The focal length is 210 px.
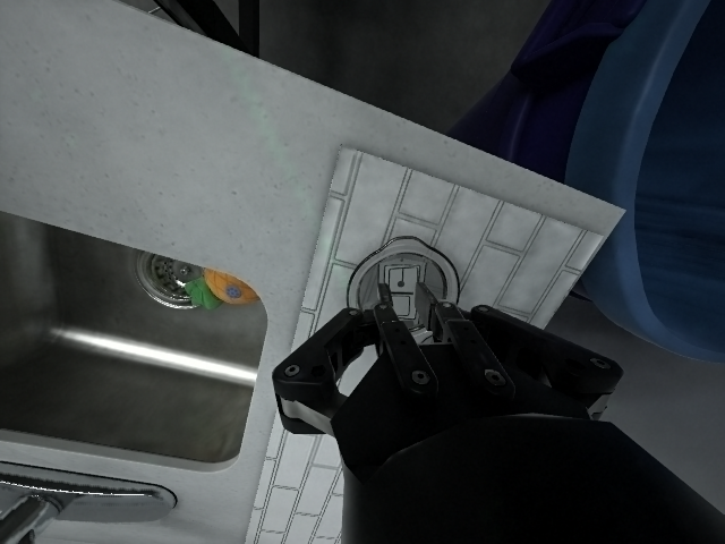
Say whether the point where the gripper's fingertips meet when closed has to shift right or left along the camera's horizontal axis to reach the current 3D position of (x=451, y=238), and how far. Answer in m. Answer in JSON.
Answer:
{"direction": "right", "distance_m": 0.040}

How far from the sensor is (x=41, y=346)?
33.8cm

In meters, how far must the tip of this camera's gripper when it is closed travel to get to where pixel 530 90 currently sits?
0.347

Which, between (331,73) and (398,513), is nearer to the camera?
(398,513)

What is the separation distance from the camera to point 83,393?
0.301 m

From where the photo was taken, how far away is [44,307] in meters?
0.339

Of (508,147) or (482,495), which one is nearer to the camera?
(482,495)

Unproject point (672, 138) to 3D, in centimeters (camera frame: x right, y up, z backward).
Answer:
(70.3, 30.2, -48.7)

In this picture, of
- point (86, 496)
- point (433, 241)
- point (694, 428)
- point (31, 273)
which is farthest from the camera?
point (694, 428)

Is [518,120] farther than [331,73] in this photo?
No

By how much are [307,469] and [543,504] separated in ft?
1.038

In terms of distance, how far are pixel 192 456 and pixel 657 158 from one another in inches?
42.64

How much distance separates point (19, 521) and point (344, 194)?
459 millimetres

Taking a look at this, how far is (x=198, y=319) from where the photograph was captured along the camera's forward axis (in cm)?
36.1

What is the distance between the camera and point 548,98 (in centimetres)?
27.6

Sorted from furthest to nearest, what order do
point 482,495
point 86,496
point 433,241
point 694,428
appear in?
1. point 694,428
2. point 86,496
3. point 433,241
4. point 482,495

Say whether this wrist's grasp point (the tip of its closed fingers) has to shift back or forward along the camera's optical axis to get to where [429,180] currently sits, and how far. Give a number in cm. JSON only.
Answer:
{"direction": "back", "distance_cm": 1.8}

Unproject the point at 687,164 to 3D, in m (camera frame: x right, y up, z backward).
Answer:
(0.719, 0.237, -0.475)

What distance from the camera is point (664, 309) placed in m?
0.336

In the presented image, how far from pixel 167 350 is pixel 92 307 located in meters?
0.129

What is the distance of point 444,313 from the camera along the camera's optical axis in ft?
0.388

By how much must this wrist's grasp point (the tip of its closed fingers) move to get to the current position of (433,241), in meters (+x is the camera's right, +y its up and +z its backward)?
(0.025, 0.041, 0.004)

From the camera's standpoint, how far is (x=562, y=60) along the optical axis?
0.763ft

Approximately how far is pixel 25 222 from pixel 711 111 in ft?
3.919

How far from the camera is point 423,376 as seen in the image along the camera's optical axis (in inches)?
2.84

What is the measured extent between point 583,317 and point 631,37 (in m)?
0.682

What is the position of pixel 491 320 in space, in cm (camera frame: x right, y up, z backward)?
(6.8, -2.6, -11.4)
